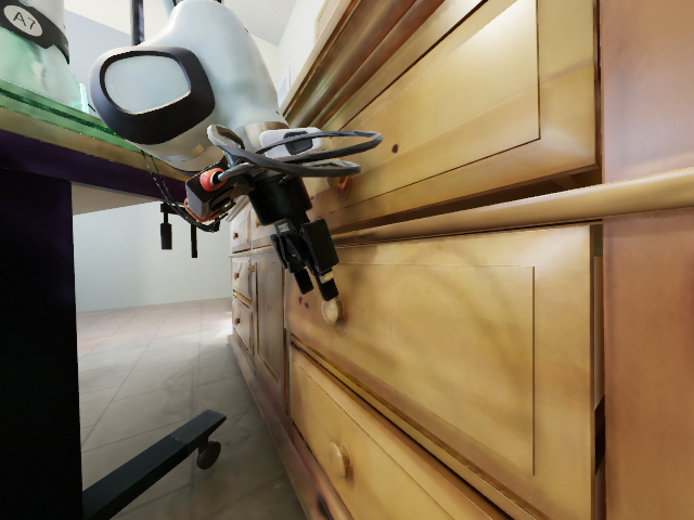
Distance of the drawer located at <246, 324> from the lens, in inches? 39.6 in
The spot at pixel <344, 404> — depth, in inches? 14.2 in
If I'm looking through this camera, how far away is the spot at pixel <257, 420>, in inches? 30.8 in
From where this photo was taken, how far away is the spot at pixel <185, 462>, in inches? 24.7 in
Give me the depth of the spot at pixel <226, 120>. Report lengths in inches. 9.7 in
Work out how far the spot at pixel <349, 403> is from the camera's viewpoint. Report lengths in inches. 13.8 in
How much distance lies between the spot at pixel <91, 367> and the drawer located at <246, 324>, point to point, in inches? 38.4 in
Camera-to-spot at pixel <606, 94> range, in inches? 5.2 in
